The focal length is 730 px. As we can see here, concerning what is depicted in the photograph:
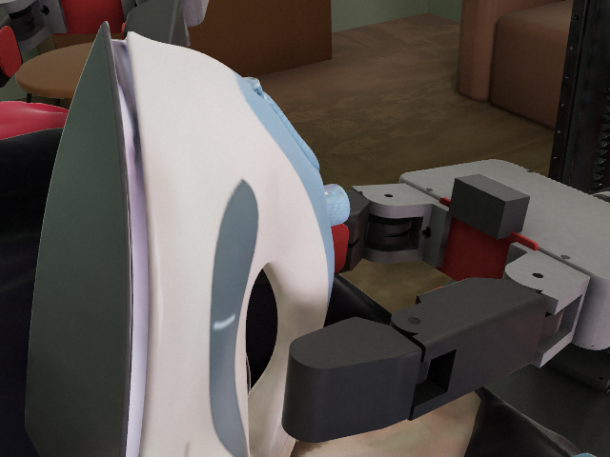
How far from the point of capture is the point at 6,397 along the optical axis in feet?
1.504

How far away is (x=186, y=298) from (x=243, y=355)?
57mm

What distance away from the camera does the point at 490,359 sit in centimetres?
35.2

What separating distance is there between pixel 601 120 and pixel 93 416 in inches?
35.61

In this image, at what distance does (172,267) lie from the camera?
0.876ft

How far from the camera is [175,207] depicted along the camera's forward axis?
268 millimetres

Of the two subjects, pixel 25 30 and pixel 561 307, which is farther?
pixel 25 30

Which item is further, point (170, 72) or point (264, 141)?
point (264, 141)

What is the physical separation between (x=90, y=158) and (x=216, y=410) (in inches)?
4.59

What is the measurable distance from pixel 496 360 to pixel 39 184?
19.79 inches

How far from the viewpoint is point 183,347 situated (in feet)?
0.904

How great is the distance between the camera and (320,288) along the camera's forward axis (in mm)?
360

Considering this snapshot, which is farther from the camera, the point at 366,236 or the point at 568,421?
the point at 568,421

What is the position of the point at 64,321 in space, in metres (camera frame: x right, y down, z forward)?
(-0.103, 0.040, 0.313)

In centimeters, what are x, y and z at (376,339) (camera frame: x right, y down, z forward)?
(3.1, 4.8, 31.7)

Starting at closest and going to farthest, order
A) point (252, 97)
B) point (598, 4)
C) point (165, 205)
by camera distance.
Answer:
point (165, 205) < point (252, 97) < point (598, 4)

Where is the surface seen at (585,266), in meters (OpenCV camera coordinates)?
(0.154, 0.021, 0.401)

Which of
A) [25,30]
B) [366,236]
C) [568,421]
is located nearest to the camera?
[366,236]

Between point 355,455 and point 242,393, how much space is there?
120 millimetres

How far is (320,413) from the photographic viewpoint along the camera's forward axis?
0.302 metres

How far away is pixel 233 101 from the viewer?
11.40 inches

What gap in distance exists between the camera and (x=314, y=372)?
0.963ft

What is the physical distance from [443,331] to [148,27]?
0.321 m
